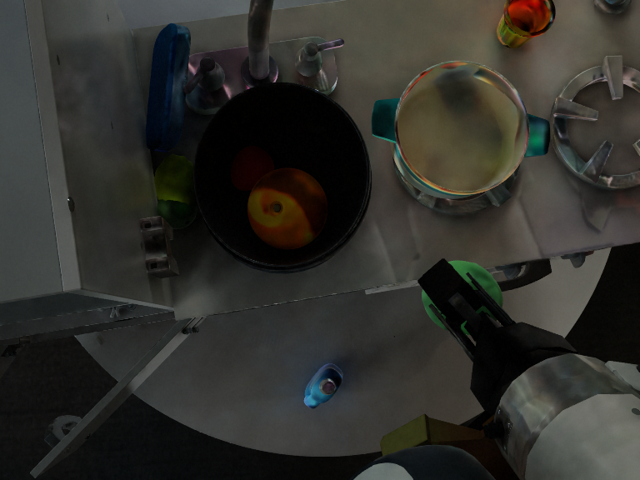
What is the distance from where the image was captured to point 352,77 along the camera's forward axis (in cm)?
79.5

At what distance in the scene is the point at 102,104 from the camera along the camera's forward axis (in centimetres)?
53.1

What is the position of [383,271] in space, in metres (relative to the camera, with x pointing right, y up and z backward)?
(0.064, -0.032, -0.774)

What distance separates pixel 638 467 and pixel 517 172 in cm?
45.0

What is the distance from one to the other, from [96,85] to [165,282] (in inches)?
9.92

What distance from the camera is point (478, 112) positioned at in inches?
30.32

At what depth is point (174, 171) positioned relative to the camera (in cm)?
73.6

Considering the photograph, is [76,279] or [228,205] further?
[228,205]

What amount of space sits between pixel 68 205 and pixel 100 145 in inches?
4.90

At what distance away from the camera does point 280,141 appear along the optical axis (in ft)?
2.515

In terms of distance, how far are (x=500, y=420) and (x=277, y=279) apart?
0.343 metres

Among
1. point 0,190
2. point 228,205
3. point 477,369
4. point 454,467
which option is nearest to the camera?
point 454,467

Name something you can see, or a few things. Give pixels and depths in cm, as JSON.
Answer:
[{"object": "orange toy food", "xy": [277, 208], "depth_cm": 70.7}, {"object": "blue sponge", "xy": [167, 60], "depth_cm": 72.2}, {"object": "white pot", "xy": [468, 122], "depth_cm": 76.8}, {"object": "orange cup", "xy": [522, 27], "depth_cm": 81.2}]

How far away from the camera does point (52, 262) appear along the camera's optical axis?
15.06 inches

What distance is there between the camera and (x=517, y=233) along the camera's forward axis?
2.584 feet

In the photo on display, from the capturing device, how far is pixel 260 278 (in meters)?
0.764

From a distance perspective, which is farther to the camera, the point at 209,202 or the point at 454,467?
the point at 209,202

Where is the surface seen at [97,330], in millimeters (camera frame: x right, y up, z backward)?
(-325, -132, -1115)
